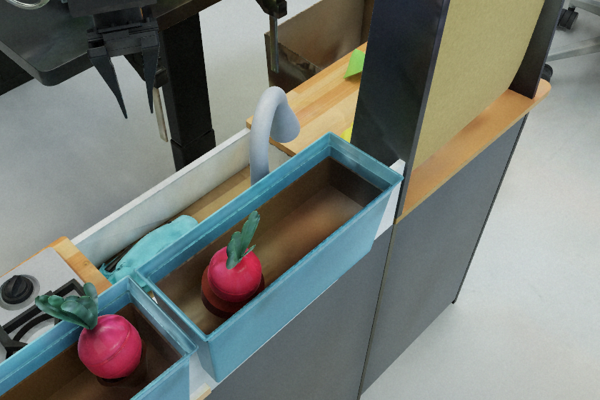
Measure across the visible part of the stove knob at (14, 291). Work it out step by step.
Actual span ~ 3.7 cm
Endpoints: (5, 302), (28, 278)
Apparent span = sqrt((28 - 5)**2 + (302 - 278)**2) = 33 px
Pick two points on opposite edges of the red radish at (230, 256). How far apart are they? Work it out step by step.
Actual span ~ 4.0 cm
Endpoints: (212, 257), (256, 256)
Apparent span = sqrt((256 - 212)**2 + (257 - 256)**2) = 44 px
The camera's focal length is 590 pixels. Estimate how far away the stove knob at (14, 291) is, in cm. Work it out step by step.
Depth = focal length * actual span / apparent span = 590 * 3.7 / 33 = 66.2 cm
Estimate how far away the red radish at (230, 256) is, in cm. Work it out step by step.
Depth = focal length * actual span / apparent span = 590 * 4.0 / 44 = 53.6 cm
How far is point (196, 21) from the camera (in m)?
1.041
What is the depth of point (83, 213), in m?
1.586
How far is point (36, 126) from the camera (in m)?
1.849
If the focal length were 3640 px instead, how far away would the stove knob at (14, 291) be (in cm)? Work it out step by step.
Depth = focal length * actual span / apparent span = 3640 * 3.7 / 33 = 408.1 cm
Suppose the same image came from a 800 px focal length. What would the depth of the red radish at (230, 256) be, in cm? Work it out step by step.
Depth = focal length * actual span / apparent span = 800 * 4.0 / 44 = 72.7 cm
